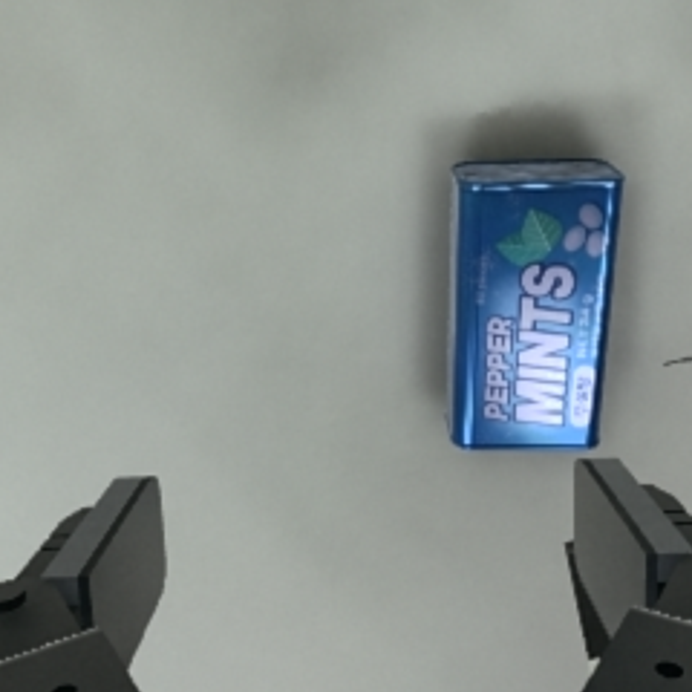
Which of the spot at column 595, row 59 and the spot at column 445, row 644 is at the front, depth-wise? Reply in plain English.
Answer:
The spot at column 595, row 59, by the look of it.
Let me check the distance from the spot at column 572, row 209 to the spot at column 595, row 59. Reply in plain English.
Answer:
approx 4.1cm
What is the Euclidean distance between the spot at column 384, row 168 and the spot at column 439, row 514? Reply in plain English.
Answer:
Best guess: 11.4cm.
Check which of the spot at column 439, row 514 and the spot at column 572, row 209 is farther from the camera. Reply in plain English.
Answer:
The spot at column 439, row 514 is deeper.
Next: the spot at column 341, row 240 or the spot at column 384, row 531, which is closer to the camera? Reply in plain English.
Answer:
It looks like the spot at column 341, row 240 is nearer.
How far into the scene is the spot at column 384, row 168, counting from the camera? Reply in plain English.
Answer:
Maybe 22.1cm.
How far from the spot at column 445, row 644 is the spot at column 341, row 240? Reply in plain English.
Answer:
15.0cm or so.
